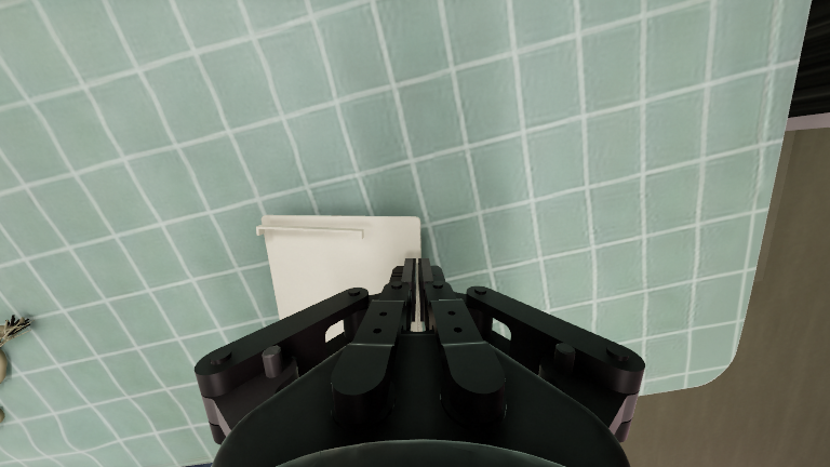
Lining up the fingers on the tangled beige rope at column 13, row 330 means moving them 321 mm to the left and 60 mm down.
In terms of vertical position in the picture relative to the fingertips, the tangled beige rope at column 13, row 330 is further down.
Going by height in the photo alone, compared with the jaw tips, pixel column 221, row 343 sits lower.
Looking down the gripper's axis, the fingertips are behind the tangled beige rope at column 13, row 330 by 30 mm.
